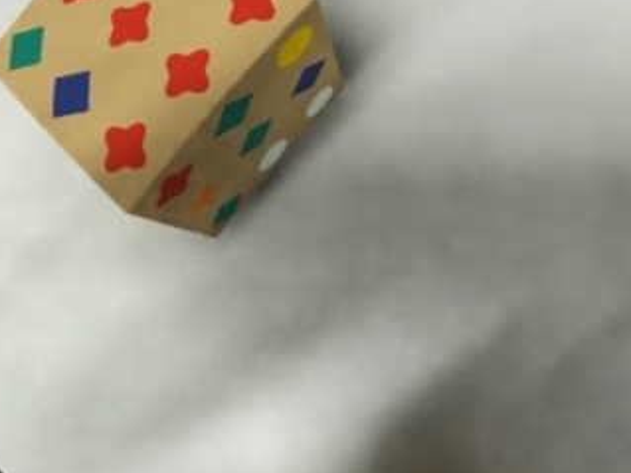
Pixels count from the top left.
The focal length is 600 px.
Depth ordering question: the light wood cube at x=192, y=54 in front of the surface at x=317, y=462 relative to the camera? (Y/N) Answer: Y
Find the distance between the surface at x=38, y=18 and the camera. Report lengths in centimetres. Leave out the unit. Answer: 12.3
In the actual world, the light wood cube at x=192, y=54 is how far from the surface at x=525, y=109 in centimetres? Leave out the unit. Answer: 9.6
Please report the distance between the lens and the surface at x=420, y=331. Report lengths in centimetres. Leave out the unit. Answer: 16.1
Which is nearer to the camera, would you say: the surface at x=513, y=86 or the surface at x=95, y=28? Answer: surface at x=95, y=28
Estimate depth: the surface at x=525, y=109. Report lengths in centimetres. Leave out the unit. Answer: 16.2
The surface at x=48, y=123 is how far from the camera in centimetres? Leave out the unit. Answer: 12.0
